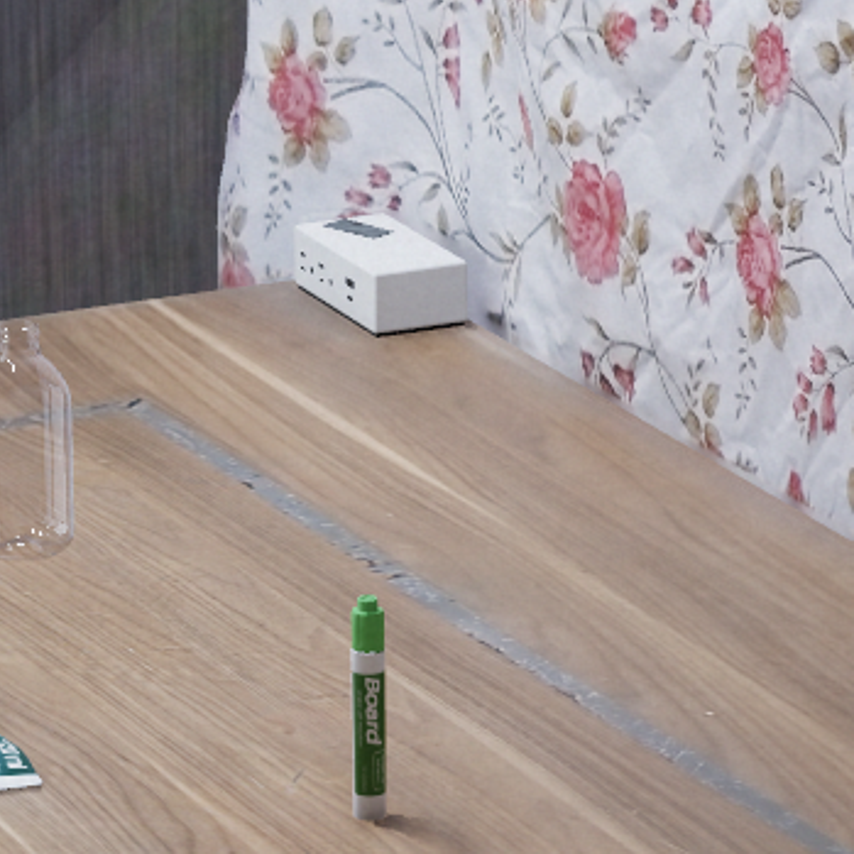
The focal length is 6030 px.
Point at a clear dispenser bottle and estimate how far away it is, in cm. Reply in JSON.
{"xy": [13, 527], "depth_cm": 355.0}
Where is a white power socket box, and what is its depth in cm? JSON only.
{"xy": [414, 289], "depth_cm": 398.7}
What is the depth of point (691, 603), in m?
3.466
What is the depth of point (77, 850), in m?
3.120
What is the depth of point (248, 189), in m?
4.235
